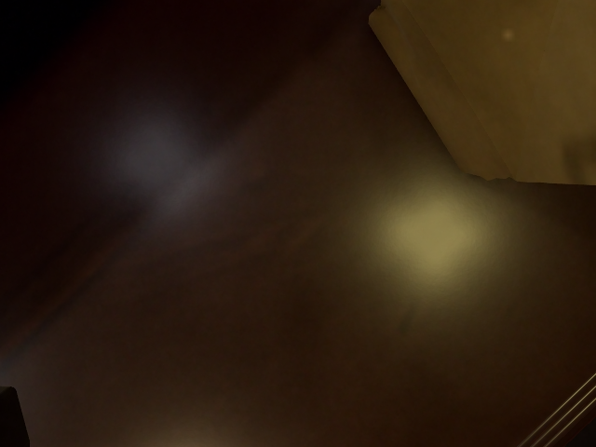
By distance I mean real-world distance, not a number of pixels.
What's the length of the vector from the point at (31, 89) to the point at (237, 374)? A rough figure will do. -> about 23 cm
How far off is the point at (425, 433) from whoever took this picture? A rough figure will do. -> about 43 cm
Give me the range from the camera to the point at (237, 374). A rough figure will do. -> about 43 cm
does the point at (521, 369) sit further than 21 cm away from the lens -> yes
I want to know how far the point at (241, 262) is from the point at (398, 63). A rough figure will do. -> about 16 cm
Camera-to-point at (241, 262) range? A rough figure will do. -> about 43 cm
If I drew a straight line from the point at (521, 369) to the point at (465, 176), how long would it be? A rough figure will do. -> about 12 cm
